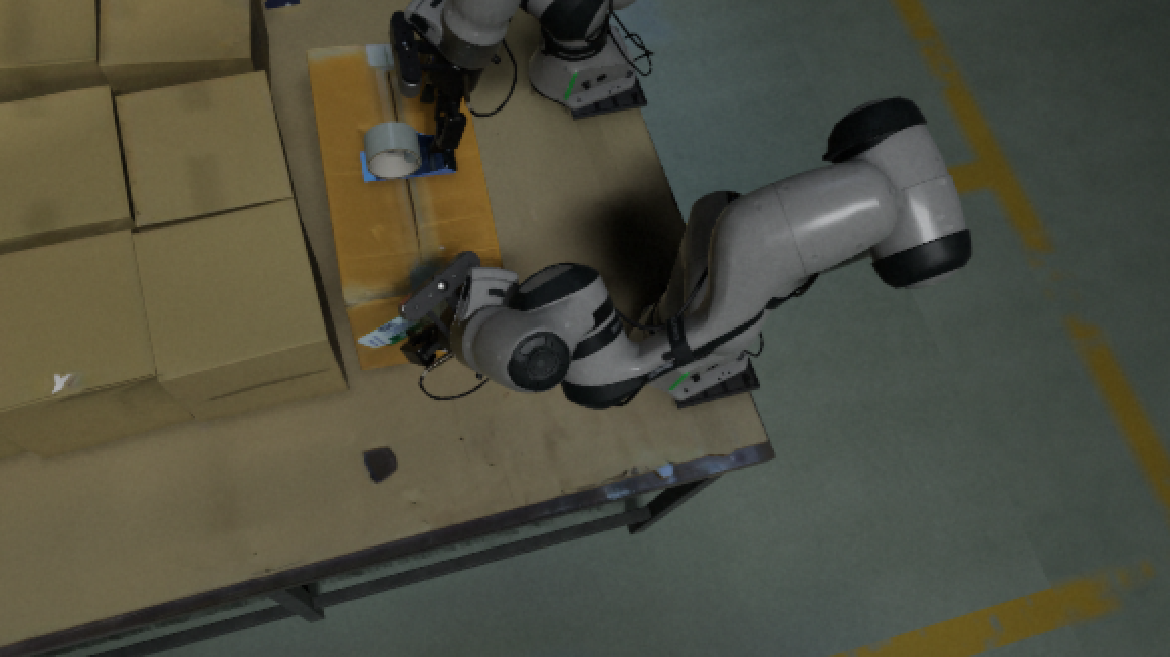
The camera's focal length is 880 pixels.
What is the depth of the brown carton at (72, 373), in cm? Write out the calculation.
Actual size ≈ 34.1 cm
Opposite edges: (39, 247), (92, 445)
Apparent size = √((92 − 39)² + (445 − 247)²) = 205 px
Depth = focal length × actual size ÷ apparent size = 880 × 34.1 ÷ 205 = 146.4 cm
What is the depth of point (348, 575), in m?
2.357
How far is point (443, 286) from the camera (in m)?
1.094
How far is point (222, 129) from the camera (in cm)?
146.7
